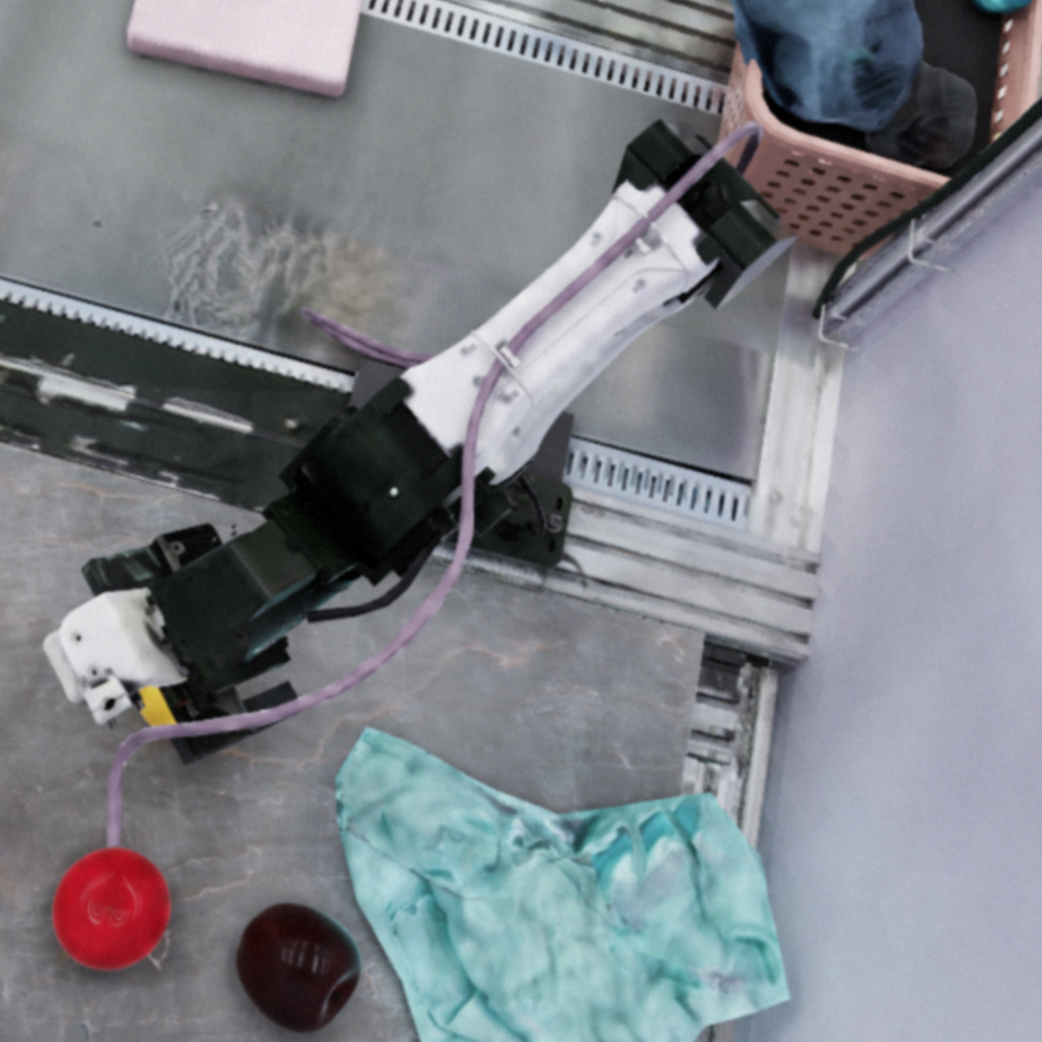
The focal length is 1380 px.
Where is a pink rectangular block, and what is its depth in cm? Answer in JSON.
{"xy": [298, 25], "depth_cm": 118.9}
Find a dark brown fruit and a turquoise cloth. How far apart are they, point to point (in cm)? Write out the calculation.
Dark brown fruit: pixel (321, 957), depth ~ 90.3 cm
Turquoise cloth: pixel (502, 877), depth ~ 96.6 cm
Difference in the image plane ~ 12.8 cm
Depth difference = 96.6 - 90.3 = 6.3 cm
Distance = sqrt(difference in the image plane**2 + depth difference**2) = sqrt(12.8**2 + 6.3**2) = 14.3 cm
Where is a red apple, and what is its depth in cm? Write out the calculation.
Location: (128, 908)
Edge pixels: (69, 868), (151, 950)
Apparent size = sqrt((151 - 69)**2 + (950 - 868)**2) = 116 px
True size ~ 7.8 cm
Distance = focal length * true size / apparent size = 1380 * 7.8 / 116 = 92.8 cm
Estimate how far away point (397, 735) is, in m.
1.035
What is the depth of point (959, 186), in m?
0.985
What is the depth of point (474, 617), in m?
1.075
